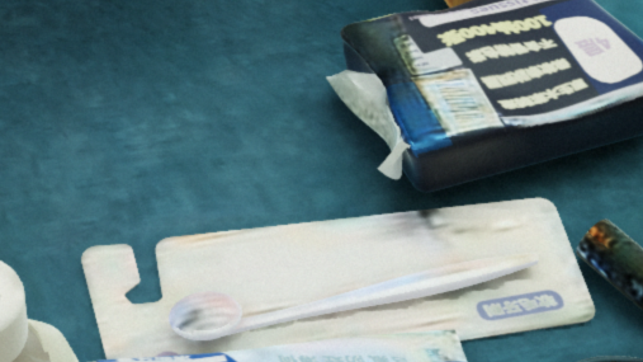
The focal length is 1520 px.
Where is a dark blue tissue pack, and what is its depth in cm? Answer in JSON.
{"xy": [510, 111], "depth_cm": 74.1}
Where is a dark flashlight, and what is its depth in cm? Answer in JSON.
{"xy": [630, 268], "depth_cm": 71.4}
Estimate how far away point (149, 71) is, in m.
0.806
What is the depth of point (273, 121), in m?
0.790
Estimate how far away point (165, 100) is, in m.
0.794
